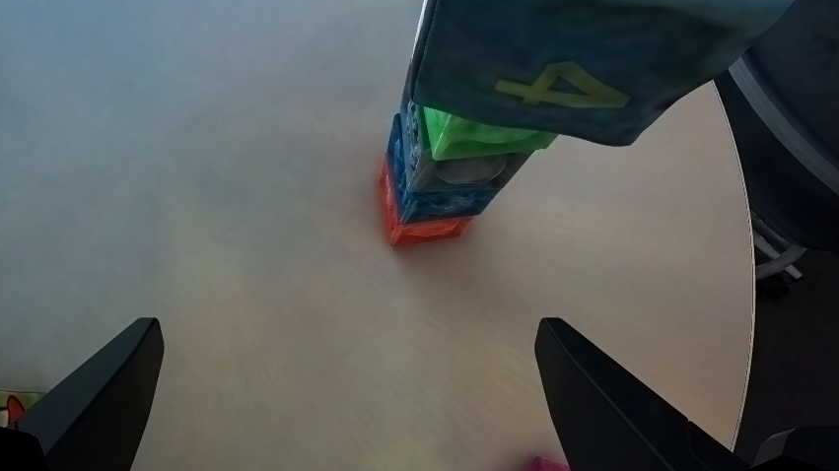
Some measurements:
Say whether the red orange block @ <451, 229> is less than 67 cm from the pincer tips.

Yes.

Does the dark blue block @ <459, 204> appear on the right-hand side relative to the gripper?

Yes.

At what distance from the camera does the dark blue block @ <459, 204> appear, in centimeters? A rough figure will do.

Looks like 34 cm.

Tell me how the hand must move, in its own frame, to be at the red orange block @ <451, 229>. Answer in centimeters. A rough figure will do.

The hand-frame displacement from the fingertips to the red orange block @ <451, 229> is 8 cm to the right, 12 cm down and 23 cm forward.

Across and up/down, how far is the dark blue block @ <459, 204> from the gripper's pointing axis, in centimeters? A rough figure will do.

In the gripper's frame, pointing the fingers straight at the dark blue block @ <459, 204> calls for a shift of 7 cm to the right and 8 cm down.

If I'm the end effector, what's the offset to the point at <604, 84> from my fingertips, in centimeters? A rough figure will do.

Approximately 7 cm to the right, 4 cm up and 6 cm forward.

